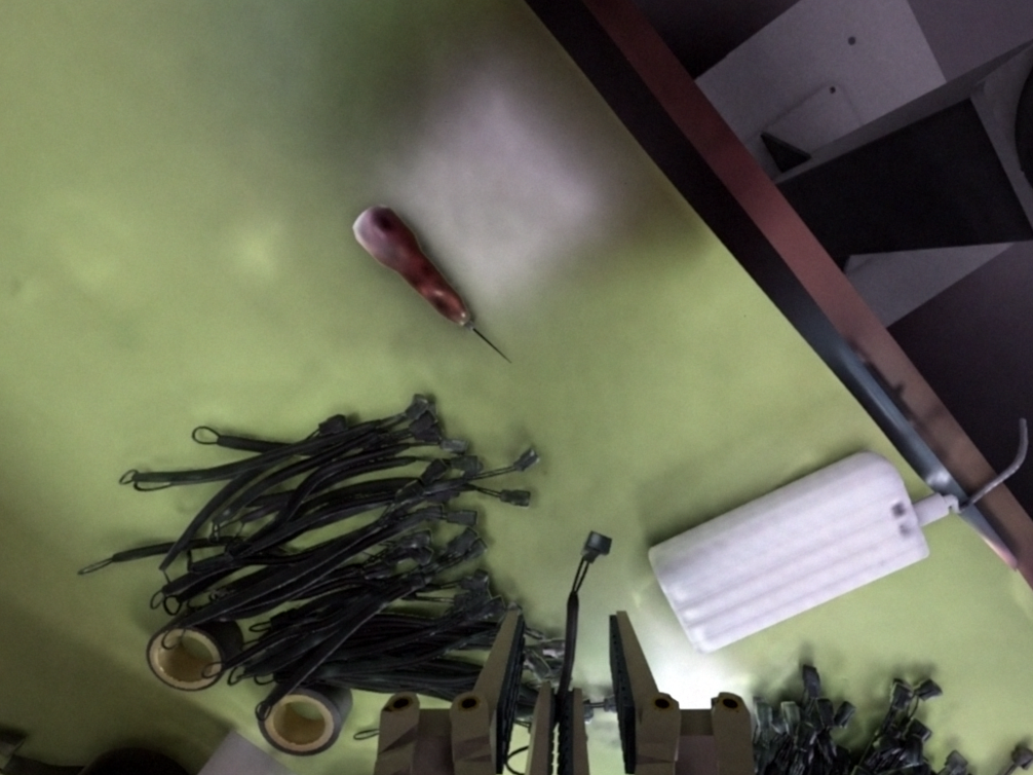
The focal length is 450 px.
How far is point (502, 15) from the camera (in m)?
0.230
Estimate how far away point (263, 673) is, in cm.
28.3
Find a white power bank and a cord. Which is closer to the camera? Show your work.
White power bank: at (739, 571), depth ≈ 25.9 cm
Cord: at (598, 541), depth ≈ 16.6 cm
Compare the depths: 16.6 < 25.9
Closer to the camera: cord
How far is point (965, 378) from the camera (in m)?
1.060
